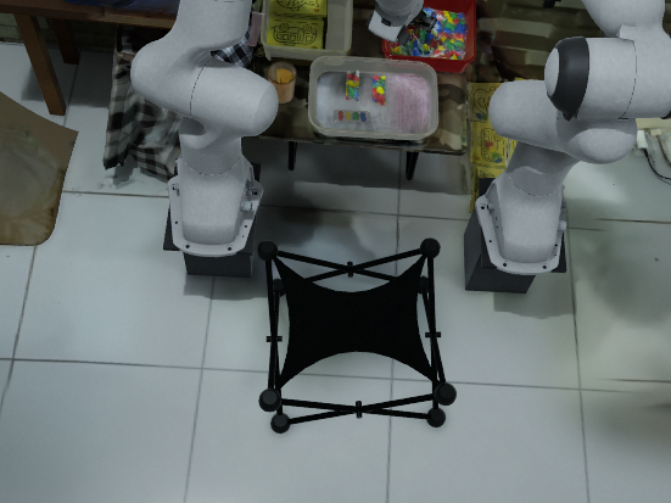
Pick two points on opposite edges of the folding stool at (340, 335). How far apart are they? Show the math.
Physical size ≈ 35.3 cm
Edges: (266, 336), (440, 334)
Size in pixels = sqrt((440 - 266)^2 + (336 - 334)^2) = 174 px
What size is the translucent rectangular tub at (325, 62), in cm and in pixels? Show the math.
Physical size ≈ 27.6 cm
Edges: (308, 94), (438, 101)
Size in pixels = sqrt((438 - 308)^2 + (101 - 94)^2) = 130 px
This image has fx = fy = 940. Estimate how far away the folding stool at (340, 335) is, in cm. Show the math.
Distance from the camera = focal length * physical size / size in pixels = 940 * 35.3 / 174 = 190.7 cm
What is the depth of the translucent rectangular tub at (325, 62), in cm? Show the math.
Distance from the camera = focal length * physical size / size in pixels = 940 * 27.6 / 130 = 199.6 cm
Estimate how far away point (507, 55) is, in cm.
232.3
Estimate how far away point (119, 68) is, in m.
1.89
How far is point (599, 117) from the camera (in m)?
1.34
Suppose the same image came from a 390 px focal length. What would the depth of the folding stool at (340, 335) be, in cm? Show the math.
Distance from the camera = focal length * physical size / size in pixels = 390 * 35.3 / 174 = 79.1 cm
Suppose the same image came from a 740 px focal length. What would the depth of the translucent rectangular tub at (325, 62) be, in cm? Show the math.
Distance from the camera = focal length * physical size / size in pixels = 740 * 27.6 / 130 = 157.1 cm
